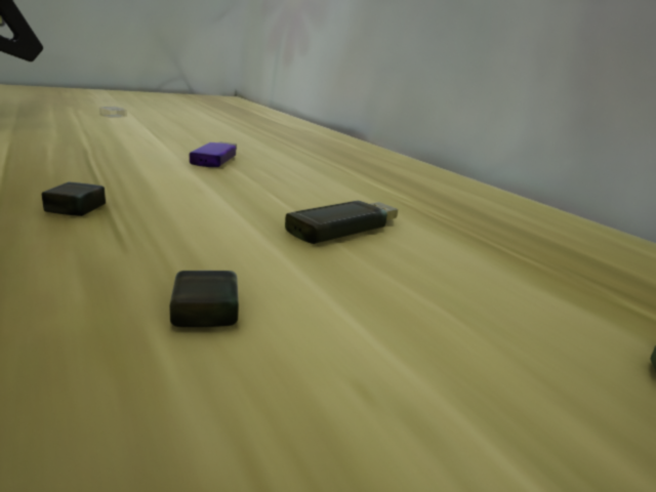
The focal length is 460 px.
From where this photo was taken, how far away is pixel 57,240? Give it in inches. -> approximately 6.2 in
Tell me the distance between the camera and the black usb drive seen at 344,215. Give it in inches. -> approximately 7.4 in
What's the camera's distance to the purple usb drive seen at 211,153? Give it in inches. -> approximately 10.6 in
